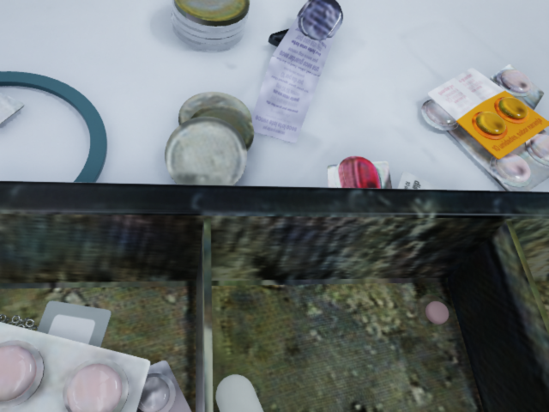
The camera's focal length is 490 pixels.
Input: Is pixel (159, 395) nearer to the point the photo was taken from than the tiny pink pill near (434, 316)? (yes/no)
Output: yes
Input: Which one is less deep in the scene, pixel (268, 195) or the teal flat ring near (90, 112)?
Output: pixel (268, 195)
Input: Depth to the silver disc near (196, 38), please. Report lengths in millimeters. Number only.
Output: 171
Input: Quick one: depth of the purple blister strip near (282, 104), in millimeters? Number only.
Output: 164
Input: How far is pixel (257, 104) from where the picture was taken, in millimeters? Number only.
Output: 162
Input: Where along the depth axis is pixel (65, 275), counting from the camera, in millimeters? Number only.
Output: 117
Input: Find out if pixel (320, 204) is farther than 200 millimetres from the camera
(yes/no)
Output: no
